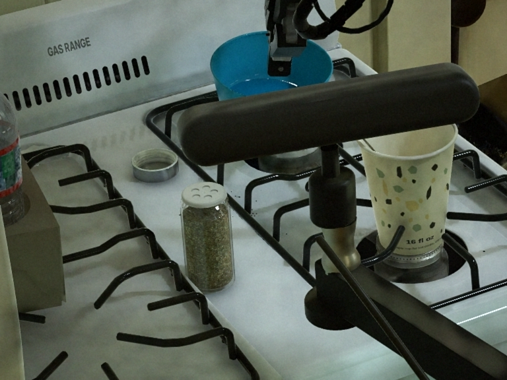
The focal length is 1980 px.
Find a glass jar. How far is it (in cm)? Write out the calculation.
Position in the image: (201, 256)
Endpoints: (182, 247), (233, 243)
Size in the image = sqrt((233 - 182)^2 + (247 - 243)^2) = 51 px
Real size ≈ 4.3 cm
Depth = focal length * real size / size in the image = 1980 * 4.3 / 51 = 166.9 cm
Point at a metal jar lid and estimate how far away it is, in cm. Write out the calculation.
Position in the image: (148, 161)
Endpoints: (132, 165), (178, 165)
Size in the image = 178 - 132 = 46 px
Real size ≈ 4.5 cm
Depth = focal length * real size / size in the image = 1980 * 4.5 / 46 = 193.7 cm
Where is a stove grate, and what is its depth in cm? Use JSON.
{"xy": [297, 177], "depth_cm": 183.8}
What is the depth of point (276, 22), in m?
1.785
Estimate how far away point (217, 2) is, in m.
2.047
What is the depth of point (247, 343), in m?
1.616
